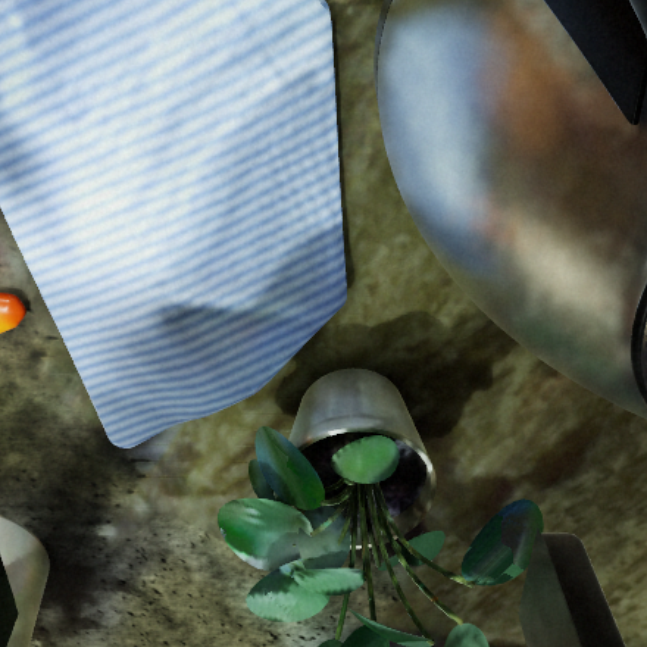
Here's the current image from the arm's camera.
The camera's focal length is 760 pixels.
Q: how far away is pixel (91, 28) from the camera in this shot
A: 294 mm
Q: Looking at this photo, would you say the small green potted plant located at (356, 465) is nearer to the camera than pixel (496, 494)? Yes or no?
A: yes
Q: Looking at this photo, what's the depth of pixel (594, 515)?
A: 491 mm
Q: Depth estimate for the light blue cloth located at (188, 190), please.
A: 332 mm
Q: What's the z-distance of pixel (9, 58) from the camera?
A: 302 mm
